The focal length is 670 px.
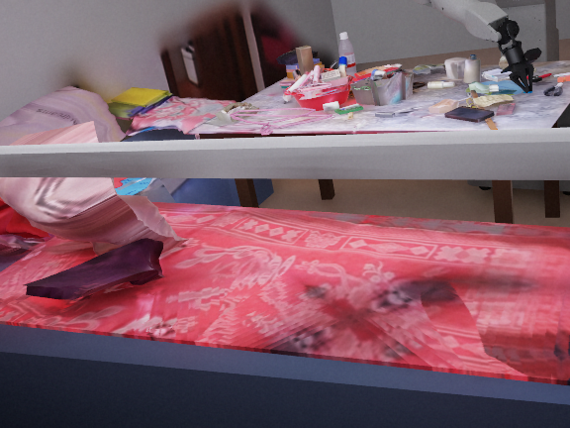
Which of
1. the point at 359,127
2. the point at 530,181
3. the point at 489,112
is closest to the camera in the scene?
the point at 489,112

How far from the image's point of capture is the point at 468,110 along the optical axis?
2.228 metres

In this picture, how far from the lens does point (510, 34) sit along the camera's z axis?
2.275 meters

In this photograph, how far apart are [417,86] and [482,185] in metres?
0.639

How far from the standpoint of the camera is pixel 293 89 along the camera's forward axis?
8.857 ft

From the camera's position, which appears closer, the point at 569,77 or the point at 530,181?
the point at 569,77

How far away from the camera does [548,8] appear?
8.890 ft

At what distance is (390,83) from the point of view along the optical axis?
2487 mm

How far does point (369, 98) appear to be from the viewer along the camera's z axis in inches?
100.58

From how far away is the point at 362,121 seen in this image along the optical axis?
7.702 ft

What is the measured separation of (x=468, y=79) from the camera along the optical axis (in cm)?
253.7

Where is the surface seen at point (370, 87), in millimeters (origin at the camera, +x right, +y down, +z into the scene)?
(316, -467, 2501)

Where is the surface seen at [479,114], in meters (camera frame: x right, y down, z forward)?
(0.617, -0.316, 2.164)

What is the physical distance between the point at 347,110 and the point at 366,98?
0.343ft

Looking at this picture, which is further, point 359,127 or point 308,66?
point 308,66

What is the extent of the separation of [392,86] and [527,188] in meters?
0.846

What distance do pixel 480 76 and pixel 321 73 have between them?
605mm
